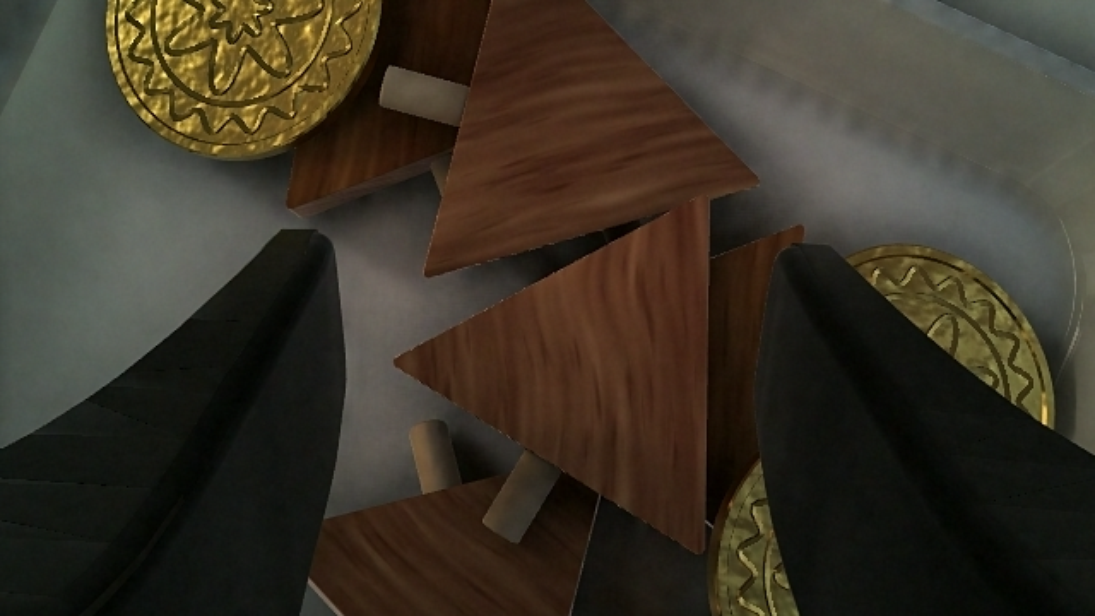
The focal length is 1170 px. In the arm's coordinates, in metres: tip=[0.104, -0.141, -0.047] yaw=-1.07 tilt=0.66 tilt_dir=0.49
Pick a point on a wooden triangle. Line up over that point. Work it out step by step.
Wooden triangle: at (587, 141)
Going straight down, the gripper lands at: (551, 324)
Error right in the image ~ 0.004 m
Error up in the image ~ 0.023 m
Image right, in the arm's axes = (cos(yaw), sin(yaw)) = (cos(-1.07), sin(-1.07)) = (0.480, -0.877)
Image up, in the arm's axes = (-sin(yaw), cos(yaw)) = (0.877, 0.480)
Move = error right * image right + error up * image up = 0.004 * (0.480, -0.877) + 0.023 * (0.877, 0.480) = (0.022, 0.008) m
New position = tip + move = (0.104, -0.141) + (0.022, 0.008) = (0.126, -0.133) m
Length of the move = sqrt(0.022**2 + 0.008**2) = 0.023 m
Lined up before moving (within 0.02 m)? 0.023 >= 0.02, so no
